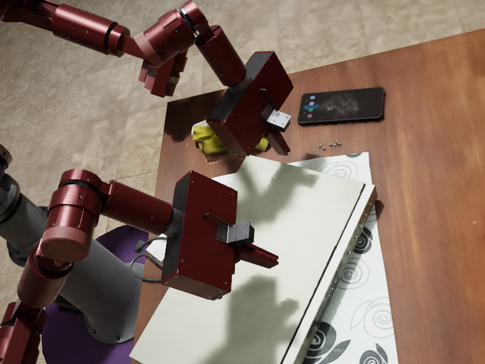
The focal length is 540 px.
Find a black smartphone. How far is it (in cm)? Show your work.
Location: (311, 103)
Edges: (299, 108), (383, 103)
Size in the image = √((383 - 299)² + (108 - 103)²) = 84 px
True size ≈ 17.0 cm
Distance from the camera = focal length · true size / size in the image = 540 · 17.0 / 84 = 109.3 cm
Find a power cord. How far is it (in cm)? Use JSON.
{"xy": [161, 246], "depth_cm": 104.1}
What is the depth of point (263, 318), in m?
0.846
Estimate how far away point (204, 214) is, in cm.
73.9
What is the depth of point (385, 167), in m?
0.984
